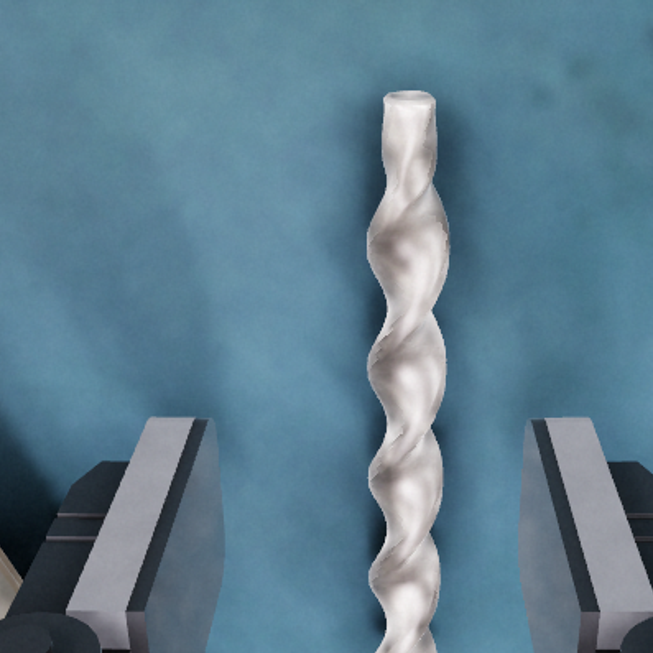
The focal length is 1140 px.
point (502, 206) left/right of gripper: right
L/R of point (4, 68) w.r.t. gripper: left
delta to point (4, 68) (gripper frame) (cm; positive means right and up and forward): -4.0, 4.5, 2.0
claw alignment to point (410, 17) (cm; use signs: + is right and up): 0.4, 5.0
